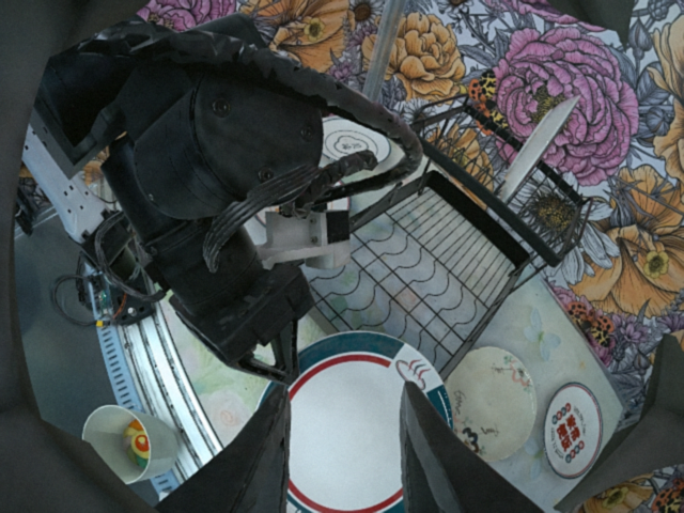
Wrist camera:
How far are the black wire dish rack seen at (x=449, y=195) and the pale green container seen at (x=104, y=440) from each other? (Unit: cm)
75.2 cm
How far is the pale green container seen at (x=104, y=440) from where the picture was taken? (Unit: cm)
25.0 cm
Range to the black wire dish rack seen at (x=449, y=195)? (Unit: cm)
62.2 cm
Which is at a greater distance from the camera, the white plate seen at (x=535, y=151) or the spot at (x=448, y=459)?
the white plate seen at (x=535, y=151)
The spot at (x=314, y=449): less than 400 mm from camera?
yes
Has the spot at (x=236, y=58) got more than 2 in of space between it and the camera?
yes
